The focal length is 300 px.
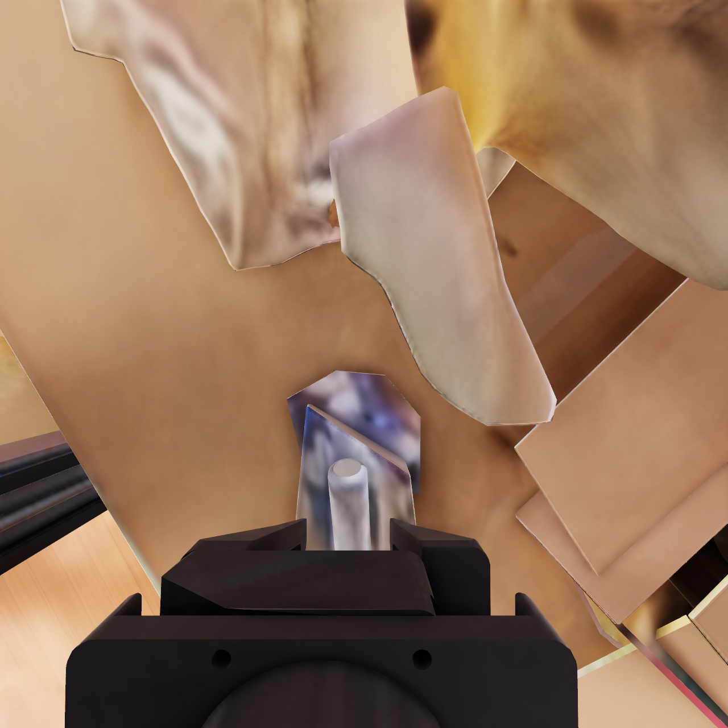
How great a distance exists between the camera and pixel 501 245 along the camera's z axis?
203 millimetres

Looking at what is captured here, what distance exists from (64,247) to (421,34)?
248 mm

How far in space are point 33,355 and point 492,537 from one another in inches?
13.55

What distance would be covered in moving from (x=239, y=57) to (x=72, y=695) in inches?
10.34

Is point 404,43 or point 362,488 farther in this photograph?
point 404,43

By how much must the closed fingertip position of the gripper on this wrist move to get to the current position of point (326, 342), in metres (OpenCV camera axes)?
(-0.017, -0.104, 0.045)

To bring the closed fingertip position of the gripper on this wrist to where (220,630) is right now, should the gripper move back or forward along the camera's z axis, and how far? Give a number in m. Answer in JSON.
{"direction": "back", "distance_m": 0.099}

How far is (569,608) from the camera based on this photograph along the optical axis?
21.3 cm

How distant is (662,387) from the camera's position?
15.0 centimetres

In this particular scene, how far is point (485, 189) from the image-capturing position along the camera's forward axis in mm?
162

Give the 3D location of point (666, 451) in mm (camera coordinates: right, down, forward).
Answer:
(147, 42, 145)

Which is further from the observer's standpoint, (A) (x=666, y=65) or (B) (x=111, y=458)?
(B) (x=111, y=458)

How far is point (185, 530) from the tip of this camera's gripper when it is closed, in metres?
0.132

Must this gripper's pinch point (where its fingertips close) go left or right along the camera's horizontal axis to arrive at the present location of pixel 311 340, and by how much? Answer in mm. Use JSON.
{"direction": "left", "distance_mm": 27}

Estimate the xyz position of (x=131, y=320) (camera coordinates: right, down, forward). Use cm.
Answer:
(-16.0, -3.0, 20.6)

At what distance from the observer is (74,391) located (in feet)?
0.682

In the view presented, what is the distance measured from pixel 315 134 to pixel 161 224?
119 millimetres

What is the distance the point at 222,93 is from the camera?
6.66 inches

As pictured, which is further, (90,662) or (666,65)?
(666,65)

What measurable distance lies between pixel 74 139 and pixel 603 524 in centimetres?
39.0

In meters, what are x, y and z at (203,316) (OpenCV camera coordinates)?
(-0.110, -0.033, 0.205)

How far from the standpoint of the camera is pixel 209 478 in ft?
0.689

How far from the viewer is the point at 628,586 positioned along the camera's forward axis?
0.131m

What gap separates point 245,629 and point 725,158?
0.211 metres

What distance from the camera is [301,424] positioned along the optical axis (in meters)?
0.187

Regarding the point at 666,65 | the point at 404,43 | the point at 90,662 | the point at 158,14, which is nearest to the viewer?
the point at 90,662

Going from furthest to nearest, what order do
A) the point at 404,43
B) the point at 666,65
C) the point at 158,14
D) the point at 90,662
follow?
the point at 404,43, the point at 158,14, the point at 666,65, the point at 90,662
